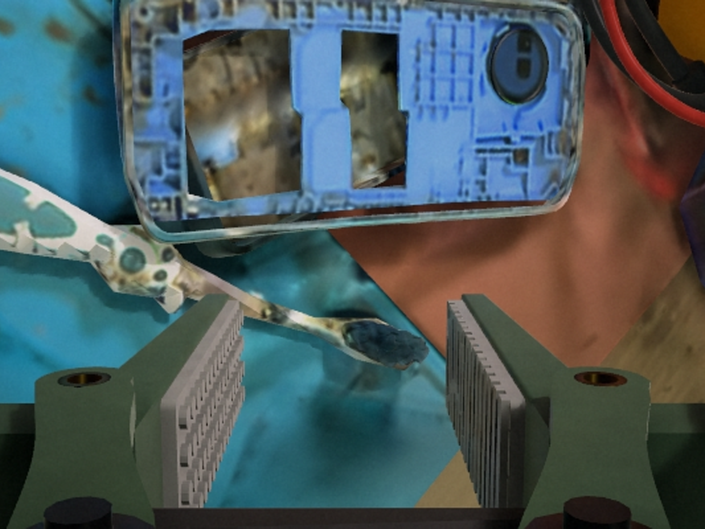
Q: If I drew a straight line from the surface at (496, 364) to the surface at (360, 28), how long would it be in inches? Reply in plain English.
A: Approximately 4.5 inches.
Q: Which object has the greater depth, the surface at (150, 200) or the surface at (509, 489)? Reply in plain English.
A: My answer is the surface at (150, 200).
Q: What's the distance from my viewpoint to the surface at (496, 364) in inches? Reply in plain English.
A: Its depth is about 5.3 inches.
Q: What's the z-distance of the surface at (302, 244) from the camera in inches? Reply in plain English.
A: 9.5 inches, roughly.
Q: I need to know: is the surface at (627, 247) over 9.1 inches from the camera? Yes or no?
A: Yes.
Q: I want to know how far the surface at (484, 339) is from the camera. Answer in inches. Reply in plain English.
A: 5.9 inches, roughly.
